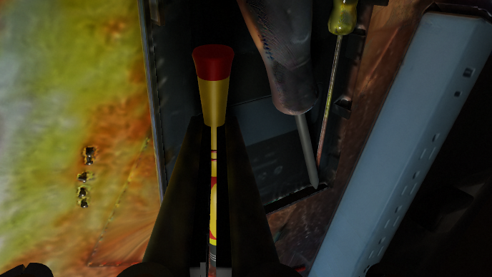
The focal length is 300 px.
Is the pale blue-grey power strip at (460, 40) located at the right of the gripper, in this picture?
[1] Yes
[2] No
1
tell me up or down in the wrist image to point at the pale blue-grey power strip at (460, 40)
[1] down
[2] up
2
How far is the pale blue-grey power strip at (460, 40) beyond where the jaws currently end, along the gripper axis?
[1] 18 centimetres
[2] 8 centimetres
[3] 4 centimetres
2
